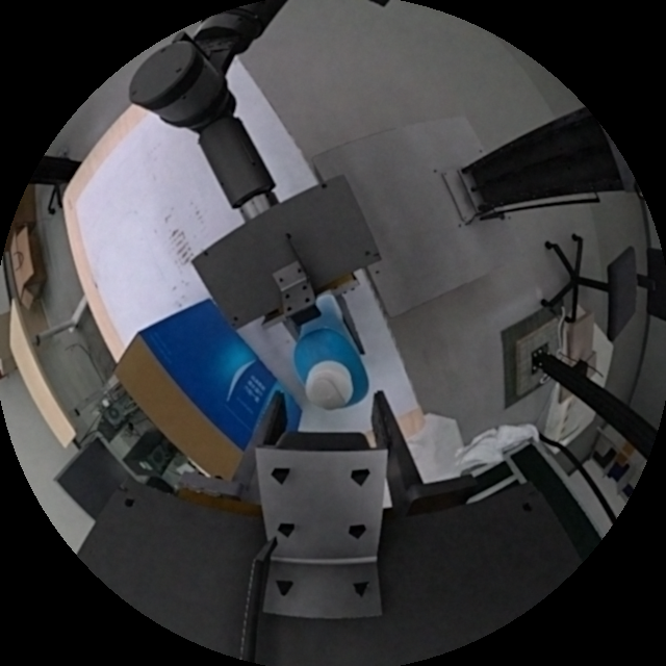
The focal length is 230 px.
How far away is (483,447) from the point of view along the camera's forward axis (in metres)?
1.253

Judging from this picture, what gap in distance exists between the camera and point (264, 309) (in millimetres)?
209

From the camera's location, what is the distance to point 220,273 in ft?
0.624

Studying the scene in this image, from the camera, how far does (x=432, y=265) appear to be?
0.638 m

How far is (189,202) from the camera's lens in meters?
0.284

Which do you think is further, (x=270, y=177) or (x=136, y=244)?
(x=136, y=244)

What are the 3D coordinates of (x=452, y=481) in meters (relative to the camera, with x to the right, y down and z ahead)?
(0.044, 0.054, 0.066)

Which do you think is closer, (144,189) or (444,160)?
(144,189)

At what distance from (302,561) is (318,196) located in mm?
213

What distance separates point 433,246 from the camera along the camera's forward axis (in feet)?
2.030

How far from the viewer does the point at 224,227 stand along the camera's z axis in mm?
300

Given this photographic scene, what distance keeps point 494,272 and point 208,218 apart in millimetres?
1194

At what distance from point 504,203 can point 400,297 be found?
406mm

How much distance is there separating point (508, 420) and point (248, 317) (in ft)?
5.893

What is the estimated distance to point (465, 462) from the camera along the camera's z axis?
4.229ft

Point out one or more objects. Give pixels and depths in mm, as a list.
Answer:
- white cloth (482, 446): 1259 mm

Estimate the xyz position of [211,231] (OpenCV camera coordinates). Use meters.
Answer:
(-0.185, -0.155, 0.301)

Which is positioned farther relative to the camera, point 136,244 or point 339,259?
point 136,244
